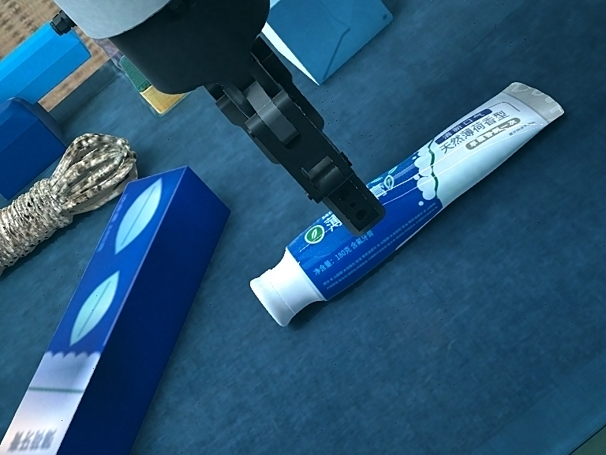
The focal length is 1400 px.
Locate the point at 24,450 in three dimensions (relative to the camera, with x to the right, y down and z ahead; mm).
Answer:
(-157, 125, 786)

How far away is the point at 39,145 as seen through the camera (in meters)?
1.13

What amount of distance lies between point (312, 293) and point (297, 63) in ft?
0.81

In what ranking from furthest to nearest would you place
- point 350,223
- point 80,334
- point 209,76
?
point 80,334
point 350,223
point 209,76

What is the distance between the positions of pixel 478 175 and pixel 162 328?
21.7 cm

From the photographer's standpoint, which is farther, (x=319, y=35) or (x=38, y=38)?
(x=38, y=38)

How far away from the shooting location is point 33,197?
102.9cm

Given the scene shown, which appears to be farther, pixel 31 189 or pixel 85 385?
pixel 31 189

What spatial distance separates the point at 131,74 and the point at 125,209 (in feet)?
0.70

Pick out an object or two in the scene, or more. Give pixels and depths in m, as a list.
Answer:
- toothpaste tube [331,254]: 0.766 m

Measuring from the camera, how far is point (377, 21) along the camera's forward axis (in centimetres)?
95.1

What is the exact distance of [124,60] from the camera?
3.654 ft

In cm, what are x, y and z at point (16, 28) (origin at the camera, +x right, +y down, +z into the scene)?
(-37.8, -26.2, 184.9)

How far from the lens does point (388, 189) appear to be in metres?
0.77

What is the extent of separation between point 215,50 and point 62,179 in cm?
37.4

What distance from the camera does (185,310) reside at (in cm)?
86.5

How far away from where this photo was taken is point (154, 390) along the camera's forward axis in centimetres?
83.1

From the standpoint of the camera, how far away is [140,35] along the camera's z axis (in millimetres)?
663
